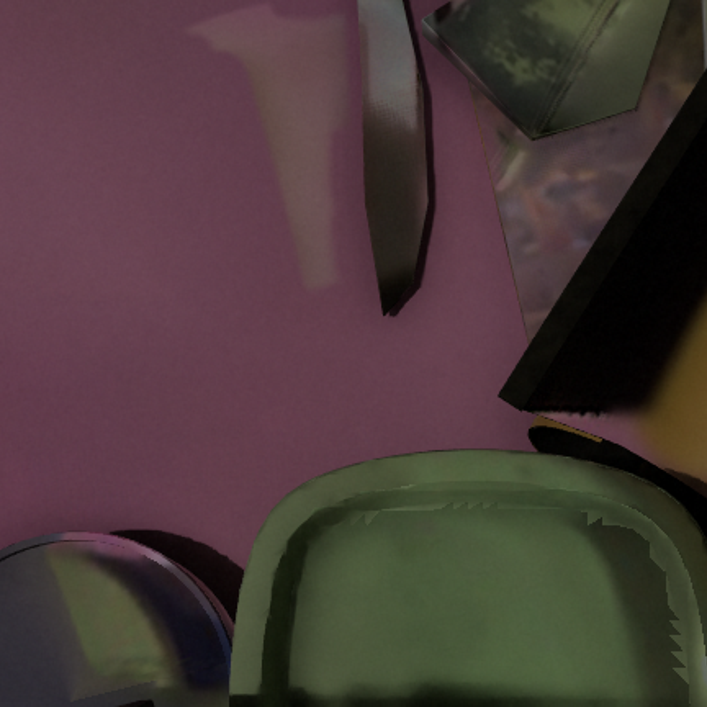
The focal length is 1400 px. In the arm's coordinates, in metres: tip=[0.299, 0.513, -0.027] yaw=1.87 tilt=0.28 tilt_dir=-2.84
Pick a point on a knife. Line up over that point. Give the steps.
Knife: pixel (405, 157)
Spot straight below the gripper: (476, 690)
Offset right in the image ≈ -0.012 m
Offset up in the image ≈ 0.123 m
Image right, in the arm's axes = (cos(yaw), sin(yaw)) = (cos(1.87), sin(1.87)) = (-0.295, 0.956)
Image up, in the arm's axes = (-sin(yaw), cos(yaw)) = (-0.956, -0.295)
Move = offset right × image right + offset up × image up = -0.012 × (-0.295, 0.956) + 0.123 × (-0.956, -0.295) = (-0.114, -0.048) m
Goal = tip + move = (0.299, 0.513) + (-0.114, -0.048) = (0.185, 0.465) m
Distance to move = √((-0.114)² + (-0.048)²) = 0.124 m
Lined up before moving (within 0.02 m)? 0.124 ≥ 0.02, so no
